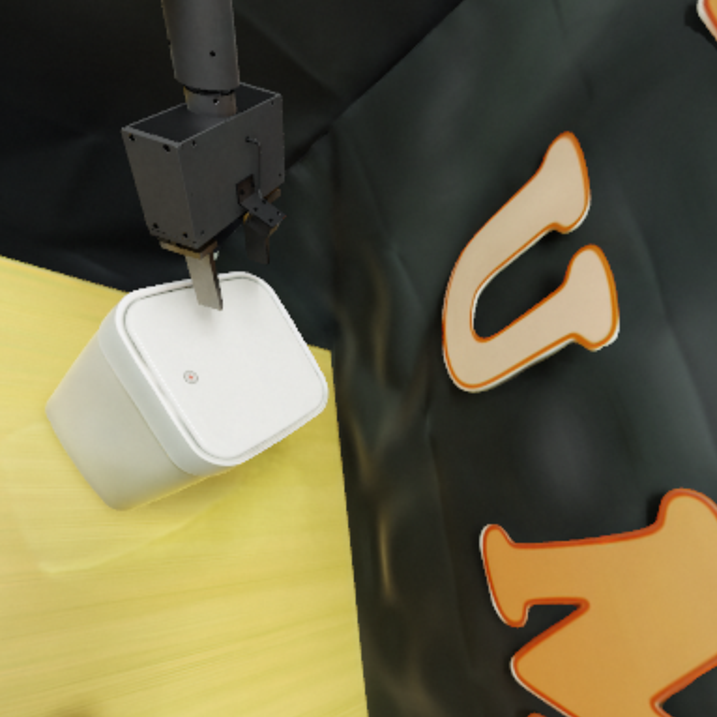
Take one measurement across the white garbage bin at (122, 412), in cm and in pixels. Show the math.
Real span ≈ 35.1 cm
Edge pixels: (65, 450), (289, 316)
Span in the image = √((289 − 65)² + (450 − 316)²) = 261 px
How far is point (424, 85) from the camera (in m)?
0.761
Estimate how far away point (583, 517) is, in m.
0.511
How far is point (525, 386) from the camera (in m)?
0.595
